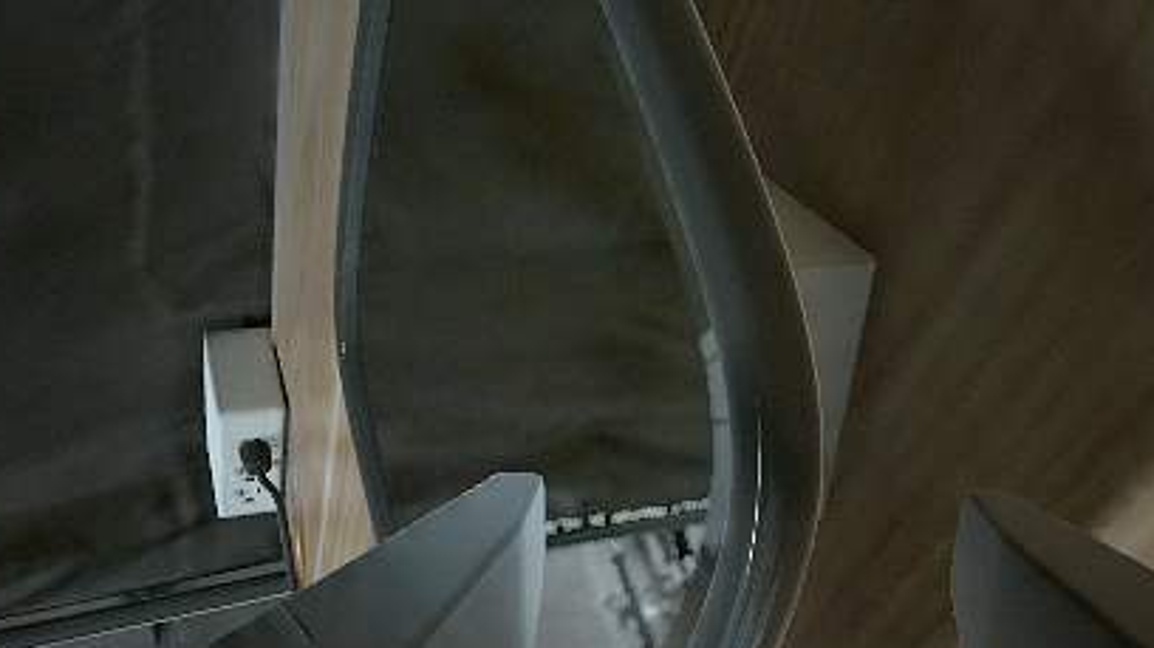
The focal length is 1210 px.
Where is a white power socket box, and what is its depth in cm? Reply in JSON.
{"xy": [236, 431], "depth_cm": 81.8}
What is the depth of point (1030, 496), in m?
0.169
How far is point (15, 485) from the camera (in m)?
0.892
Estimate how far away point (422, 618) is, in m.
0.075
